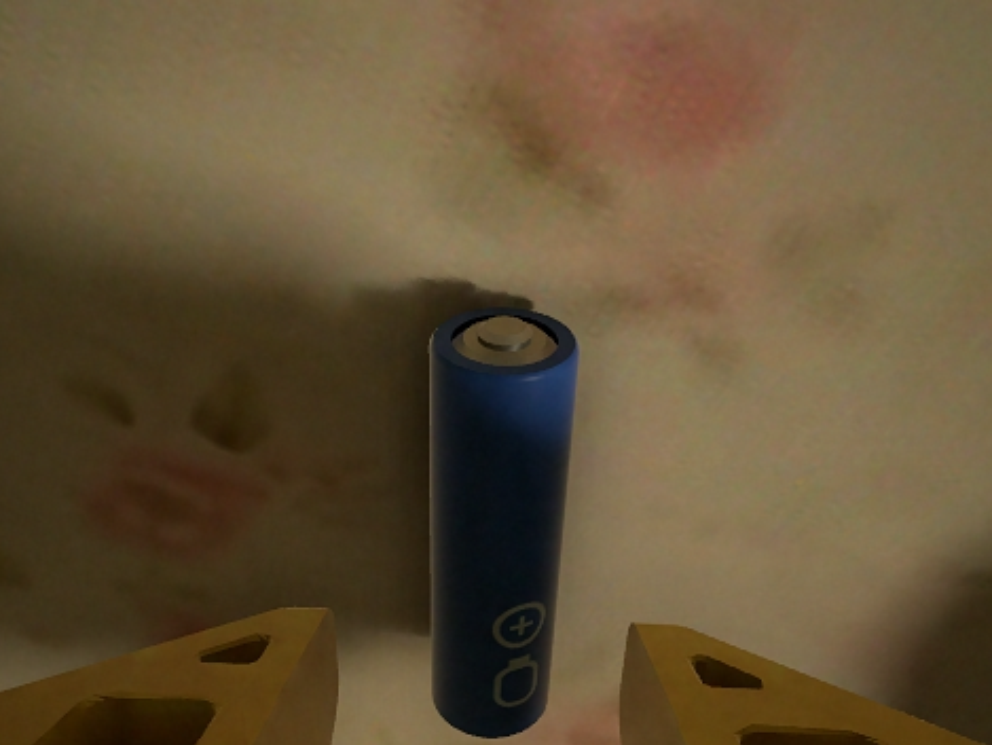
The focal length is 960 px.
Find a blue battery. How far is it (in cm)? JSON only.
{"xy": [500, 375], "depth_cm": 8.4}
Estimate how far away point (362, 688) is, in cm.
13.0
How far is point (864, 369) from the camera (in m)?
0.100
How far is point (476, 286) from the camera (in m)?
0.096
